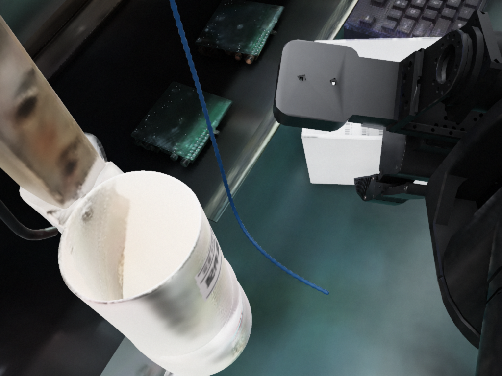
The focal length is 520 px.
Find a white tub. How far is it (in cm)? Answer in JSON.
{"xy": [140, 257], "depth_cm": 34.8}
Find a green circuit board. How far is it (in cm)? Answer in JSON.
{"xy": [178, 135], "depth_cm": 60.0}
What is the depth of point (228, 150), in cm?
60.6
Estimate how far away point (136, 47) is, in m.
0.73
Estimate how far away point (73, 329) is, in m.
0.52
